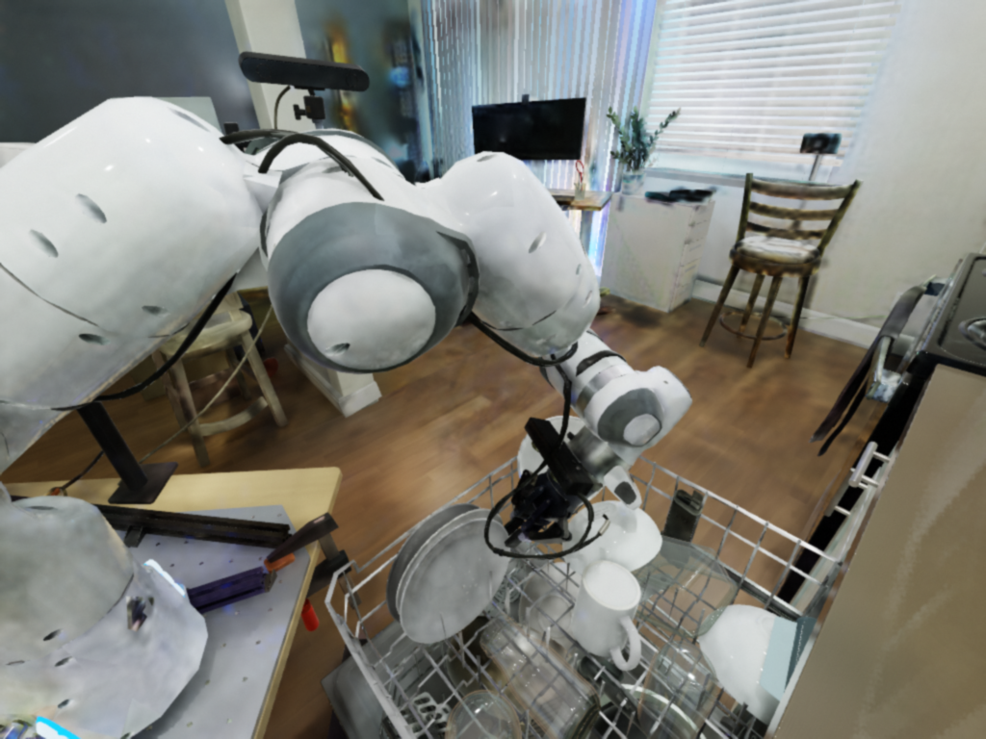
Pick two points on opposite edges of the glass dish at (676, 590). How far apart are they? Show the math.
Physical size: about 14.0 cm
Opposite edges: (652, 623), (710, 547)
Apparent size = sqrt((710 - 652)^2 + (623 - 547)^2) = 96 px
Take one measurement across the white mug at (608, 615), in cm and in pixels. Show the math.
Physical size: about 9.4 cm
Opposite edges: (571, 615), (634, 615)
Apparent size = 634 - 571 = 63 px
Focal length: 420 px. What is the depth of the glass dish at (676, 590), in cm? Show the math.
Distance from the camera = focal length * physical size / apparent size = 420 * 14.0 / 96 = 61.2 cm
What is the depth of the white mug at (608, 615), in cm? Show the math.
Distance from the camera = focal length * physical size / apparent size = 420 * 9.4 / 63 = 62.7 cm
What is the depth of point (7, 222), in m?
0.200
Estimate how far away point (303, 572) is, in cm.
59.4
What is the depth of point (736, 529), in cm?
148.1
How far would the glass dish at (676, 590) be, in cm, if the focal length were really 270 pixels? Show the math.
Distance from the camera = focal length * physical size / apparent size = 270 * 14.0 / 96 = 39.4 cm
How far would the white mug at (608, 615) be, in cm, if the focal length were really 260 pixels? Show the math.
Distance from the camera = focal length * physical size / apparent size = 260 * 9.4 / 63 = 38.8 cm
